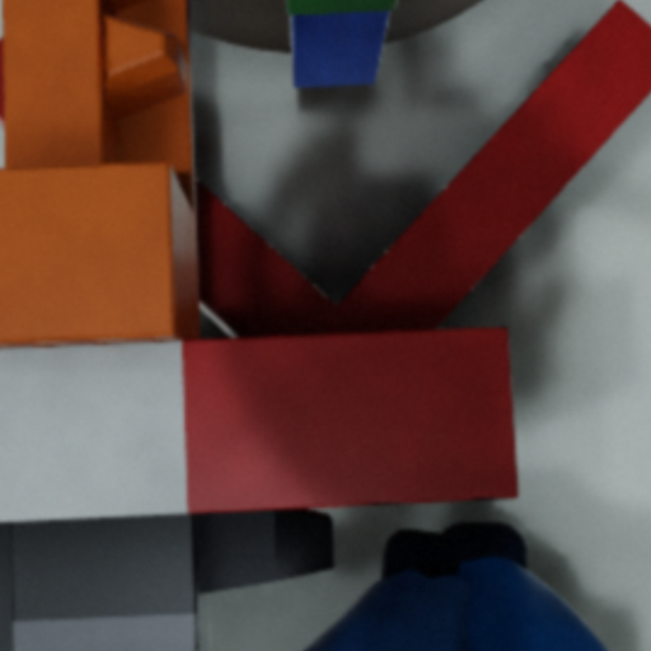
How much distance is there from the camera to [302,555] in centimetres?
8.8

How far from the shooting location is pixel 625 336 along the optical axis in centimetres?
13.0

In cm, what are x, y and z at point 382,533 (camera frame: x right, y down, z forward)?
(0.8, 3.0, 12.5)

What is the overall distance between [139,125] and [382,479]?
0.049 meters

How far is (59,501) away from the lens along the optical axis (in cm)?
7.7

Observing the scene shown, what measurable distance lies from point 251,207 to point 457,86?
3.7 cm

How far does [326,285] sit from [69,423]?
59 mm

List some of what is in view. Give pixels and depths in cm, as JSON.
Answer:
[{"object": "rack", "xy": [103, 151], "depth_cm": 8.9}]

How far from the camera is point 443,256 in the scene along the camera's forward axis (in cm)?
11.1

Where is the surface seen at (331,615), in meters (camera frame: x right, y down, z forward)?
(0.001, 0.042, 0.124)

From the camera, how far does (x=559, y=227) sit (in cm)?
13.2

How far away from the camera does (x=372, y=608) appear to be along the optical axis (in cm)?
9.4

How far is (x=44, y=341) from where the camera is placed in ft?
0.253

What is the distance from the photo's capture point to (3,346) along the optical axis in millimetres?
79
